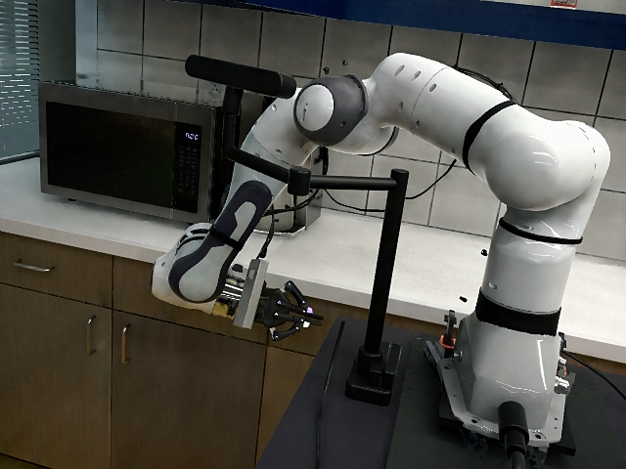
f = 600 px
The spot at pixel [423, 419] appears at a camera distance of 2.7 ft.
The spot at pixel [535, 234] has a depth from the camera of 2.6 ft.
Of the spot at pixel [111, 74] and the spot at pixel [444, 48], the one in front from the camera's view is the spot at pixel [444, 48].
